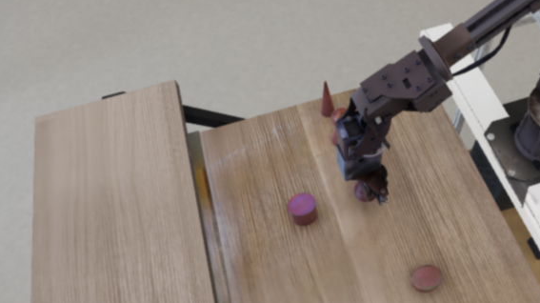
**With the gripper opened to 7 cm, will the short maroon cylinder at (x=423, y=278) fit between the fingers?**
yes

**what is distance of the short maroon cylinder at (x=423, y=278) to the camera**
57.3 cm

